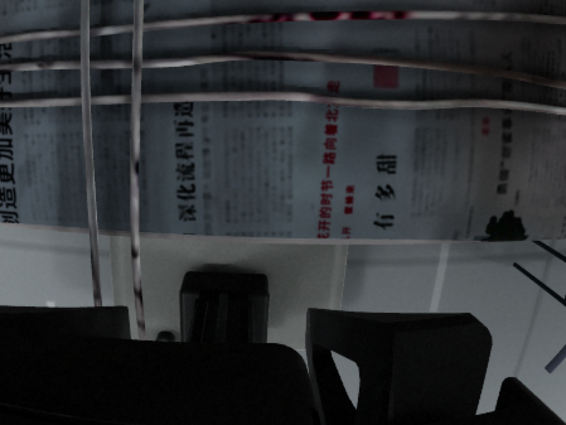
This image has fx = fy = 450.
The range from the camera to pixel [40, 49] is 21.1 cm.
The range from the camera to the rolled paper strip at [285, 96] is 22.0 cm.
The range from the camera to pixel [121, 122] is 22.7 cm.
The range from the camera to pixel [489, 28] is 22.6 cm.
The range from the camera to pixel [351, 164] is 24.3 cm.
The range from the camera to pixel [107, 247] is 102.0 cm.
